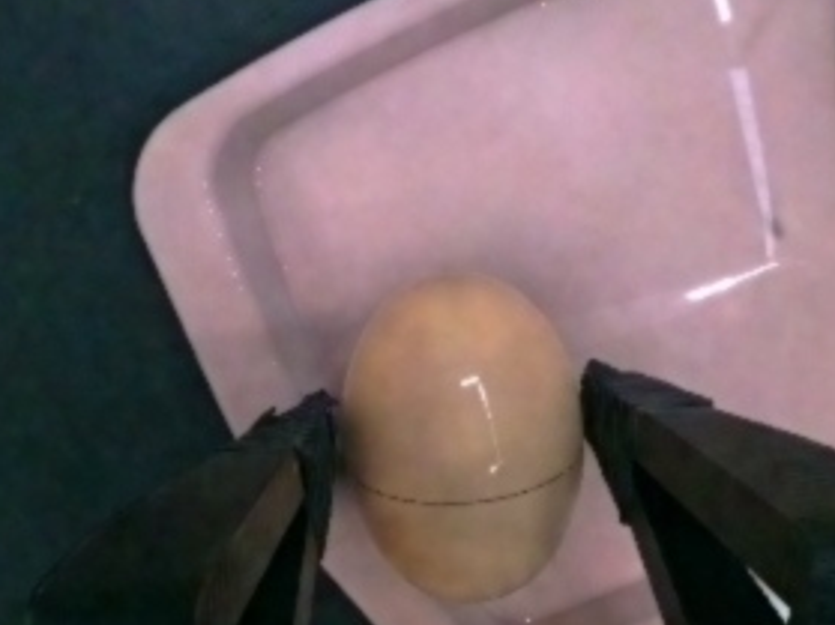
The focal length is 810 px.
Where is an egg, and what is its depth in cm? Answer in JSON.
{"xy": [459, 357], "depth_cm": 12.1}
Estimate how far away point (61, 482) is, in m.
0.17
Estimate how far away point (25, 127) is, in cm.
13.8
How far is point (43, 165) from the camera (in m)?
0.14
